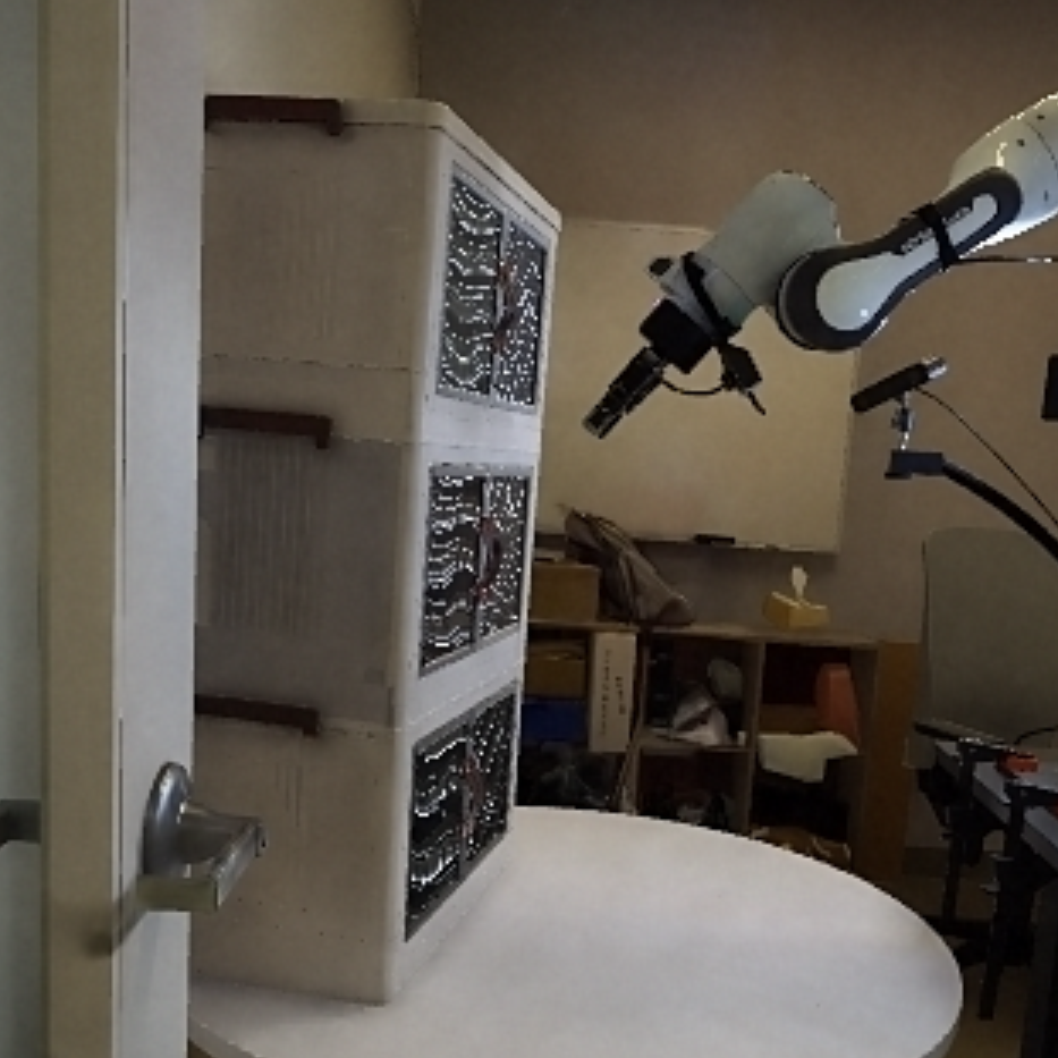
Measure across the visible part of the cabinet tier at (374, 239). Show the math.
True span: about 26.5 cm
Edge pixels: (359, 438), (384, 126)
Span in pixels = sqrt((384 - 359)^2 + (438 - 126)^2) = 313 px
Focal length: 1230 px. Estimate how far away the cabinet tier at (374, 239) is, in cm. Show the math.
Depth = focal length * true span / span in pixels = 1230 * 26.5 / 313 = 104.1 cm
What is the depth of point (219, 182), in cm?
109.6
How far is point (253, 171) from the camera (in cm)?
108.8
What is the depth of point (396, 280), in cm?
107.5
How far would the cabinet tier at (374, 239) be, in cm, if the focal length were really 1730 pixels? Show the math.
Depth = focal length * true span / span in pixels = 1730 * 26.5 / 313 = 146.5 cm
